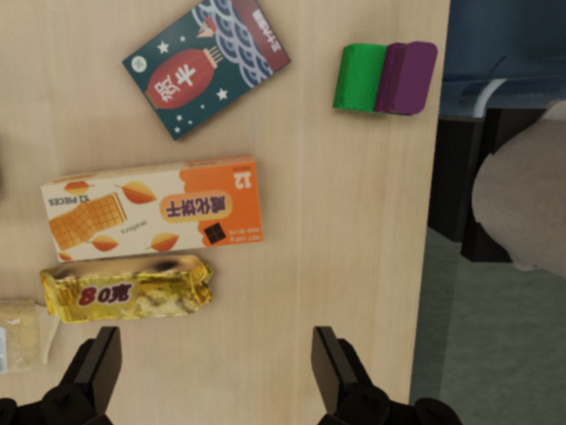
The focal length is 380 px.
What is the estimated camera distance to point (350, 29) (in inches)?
16.32

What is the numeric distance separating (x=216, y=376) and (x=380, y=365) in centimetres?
21.7

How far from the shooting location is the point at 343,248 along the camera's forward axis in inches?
18.98

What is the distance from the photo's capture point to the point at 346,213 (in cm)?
47.0

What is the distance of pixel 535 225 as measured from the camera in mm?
403

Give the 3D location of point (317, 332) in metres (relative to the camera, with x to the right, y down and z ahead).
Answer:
(0.013, 0.051, 0.168)

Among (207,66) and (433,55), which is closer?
(433,55)

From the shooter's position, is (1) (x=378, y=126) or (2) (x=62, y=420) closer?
(2) (x=62, y=420)

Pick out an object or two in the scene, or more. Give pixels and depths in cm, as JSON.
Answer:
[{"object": "gold snack packet", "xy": [104, 298], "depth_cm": 40.5}, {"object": "dark teal box", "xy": [215, 57], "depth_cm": 38.4}, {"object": "purple toy block", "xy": [401, 94], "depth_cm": 36.2}]

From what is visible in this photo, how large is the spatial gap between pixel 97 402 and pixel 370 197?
15.19 inches

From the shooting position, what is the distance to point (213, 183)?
0.382 metres

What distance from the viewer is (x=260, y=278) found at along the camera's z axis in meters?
0.479

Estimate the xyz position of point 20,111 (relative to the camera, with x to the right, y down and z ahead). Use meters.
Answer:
(-0.291, -0.113, 0.383)

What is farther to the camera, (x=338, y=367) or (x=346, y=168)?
(x=346, y=168)

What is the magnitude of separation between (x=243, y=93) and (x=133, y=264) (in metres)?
0.229

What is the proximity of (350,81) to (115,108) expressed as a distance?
0.821ft

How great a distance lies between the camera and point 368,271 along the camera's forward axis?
495 millimetres

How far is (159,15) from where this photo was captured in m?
0.381
